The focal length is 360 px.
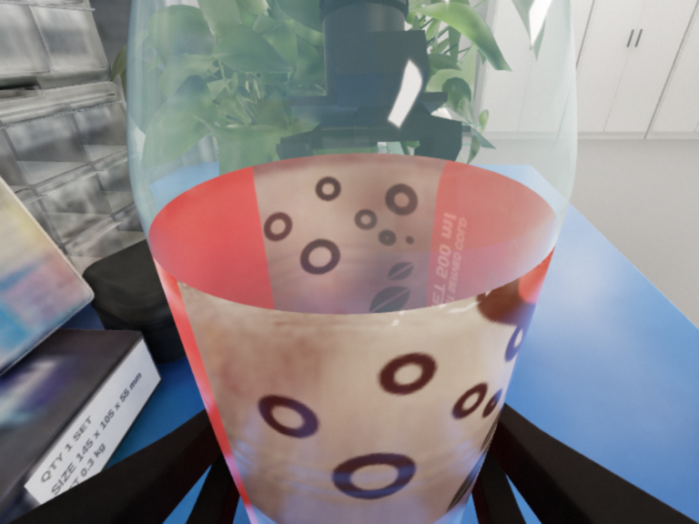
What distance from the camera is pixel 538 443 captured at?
67mm

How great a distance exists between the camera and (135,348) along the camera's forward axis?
243 mm

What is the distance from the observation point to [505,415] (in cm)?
7.8

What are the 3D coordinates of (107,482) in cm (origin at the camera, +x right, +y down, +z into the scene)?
(-4.1, 3.7, 6.0)

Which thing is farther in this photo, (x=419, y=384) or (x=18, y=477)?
(x=18, y=477)

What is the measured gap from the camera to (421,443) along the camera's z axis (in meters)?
0.047

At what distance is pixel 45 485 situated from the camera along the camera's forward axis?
0.584ft

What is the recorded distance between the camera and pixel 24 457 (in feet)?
0.571

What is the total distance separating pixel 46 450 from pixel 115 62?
0.455 metres

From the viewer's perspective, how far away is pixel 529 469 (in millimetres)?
63

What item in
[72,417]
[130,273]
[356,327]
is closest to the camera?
[356,327]

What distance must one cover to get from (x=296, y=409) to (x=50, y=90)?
395 millimetres

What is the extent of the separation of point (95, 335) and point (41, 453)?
87 mm

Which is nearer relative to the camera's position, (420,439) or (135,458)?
(420,439)

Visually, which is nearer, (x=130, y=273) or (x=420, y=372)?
(x=420, y=372)

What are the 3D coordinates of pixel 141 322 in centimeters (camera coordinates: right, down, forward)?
(-15.3, 4.4, 26.2)

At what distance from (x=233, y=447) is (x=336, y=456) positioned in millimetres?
20

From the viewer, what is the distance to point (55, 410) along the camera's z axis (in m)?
0.196

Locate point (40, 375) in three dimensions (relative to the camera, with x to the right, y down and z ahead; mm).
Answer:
(-189, 69, 218)

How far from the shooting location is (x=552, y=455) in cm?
6.3

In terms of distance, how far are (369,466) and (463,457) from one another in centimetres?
1.7

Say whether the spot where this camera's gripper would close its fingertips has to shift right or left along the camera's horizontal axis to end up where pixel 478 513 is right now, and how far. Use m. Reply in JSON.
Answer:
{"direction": "right", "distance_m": 0.031}

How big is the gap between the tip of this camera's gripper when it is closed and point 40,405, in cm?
20.0

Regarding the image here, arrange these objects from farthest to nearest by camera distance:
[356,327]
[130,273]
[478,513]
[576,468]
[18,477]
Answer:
[130,273]
[18,477]
[478,513]
[576,468]
[356,327]

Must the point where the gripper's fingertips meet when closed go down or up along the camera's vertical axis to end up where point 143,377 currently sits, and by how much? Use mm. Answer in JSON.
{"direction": "down", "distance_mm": 41}

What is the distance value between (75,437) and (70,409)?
0.049ft

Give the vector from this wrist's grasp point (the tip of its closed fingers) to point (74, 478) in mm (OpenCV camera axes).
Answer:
(-152, 78, 86)
